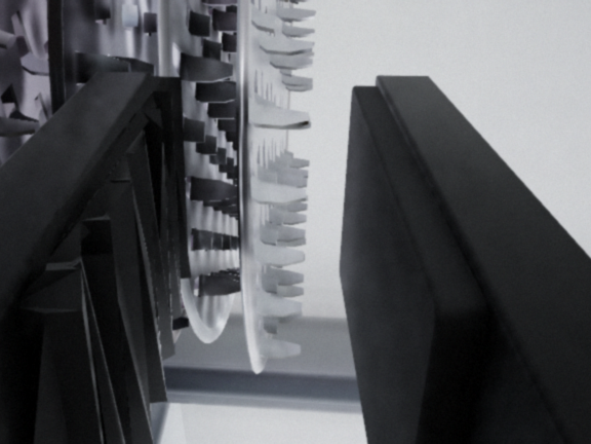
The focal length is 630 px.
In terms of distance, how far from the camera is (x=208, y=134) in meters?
0.11

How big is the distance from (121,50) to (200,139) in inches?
0.73

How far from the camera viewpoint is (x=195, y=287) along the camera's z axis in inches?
5.76

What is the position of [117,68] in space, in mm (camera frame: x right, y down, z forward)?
(-21, -18, 76)

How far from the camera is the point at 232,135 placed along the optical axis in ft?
0.45

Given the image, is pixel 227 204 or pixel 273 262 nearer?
pixel 273 262

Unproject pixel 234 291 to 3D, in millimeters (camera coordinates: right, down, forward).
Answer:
(-11, 12, 111)

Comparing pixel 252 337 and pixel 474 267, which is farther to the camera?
pixel 252 337

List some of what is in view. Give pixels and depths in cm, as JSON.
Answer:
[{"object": "silver spiked disc", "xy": [259, 132], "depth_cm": 8.7}]

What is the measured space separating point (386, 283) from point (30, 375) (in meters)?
0.03

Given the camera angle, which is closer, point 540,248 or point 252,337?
point 540,248

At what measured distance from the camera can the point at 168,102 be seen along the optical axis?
6.9 centimetres

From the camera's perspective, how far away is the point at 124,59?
0.287ft

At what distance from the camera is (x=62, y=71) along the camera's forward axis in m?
0.07

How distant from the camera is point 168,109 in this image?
69 millimetres

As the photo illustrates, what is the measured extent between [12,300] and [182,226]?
0.05 meters

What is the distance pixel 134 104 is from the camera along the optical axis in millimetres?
64

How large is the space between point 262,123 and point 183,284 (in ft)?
0.11
